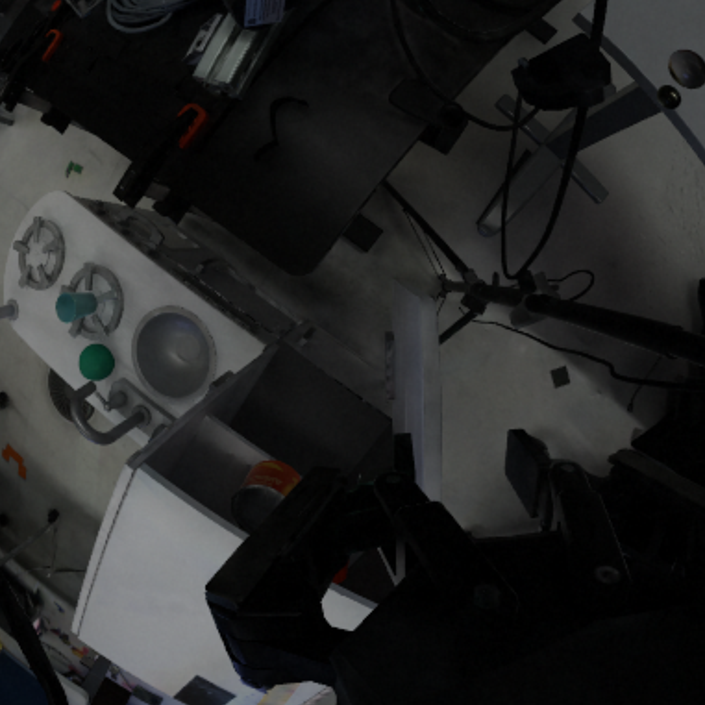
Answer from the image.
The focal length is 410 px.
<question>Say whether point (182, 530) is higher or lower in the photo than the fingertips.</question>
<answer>Lower.</answer>
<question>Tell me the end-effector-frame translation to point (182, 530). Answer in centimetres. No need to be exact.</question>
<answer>18cm to the left; 10cm down; 7cm forward.</answer>
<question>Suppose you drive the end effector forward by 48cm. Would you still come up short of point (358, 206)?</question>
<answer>Nope.</answer>
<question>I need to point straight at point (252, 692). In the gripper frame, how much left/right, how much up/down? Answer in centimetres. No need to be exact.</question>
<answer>17cm to the left; 32cm down.</answer>
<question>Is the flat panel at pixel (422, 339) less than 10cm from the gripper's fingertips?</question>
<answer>Yep.</answer>
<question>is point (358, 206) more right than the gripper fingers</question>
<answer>Nope.</answer>
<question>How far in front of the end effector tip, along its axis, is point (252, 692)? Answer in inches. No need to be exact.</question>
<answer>3in.</answer>
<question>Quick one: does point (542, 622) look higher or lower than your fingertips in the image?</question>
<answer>Lower.</answer>
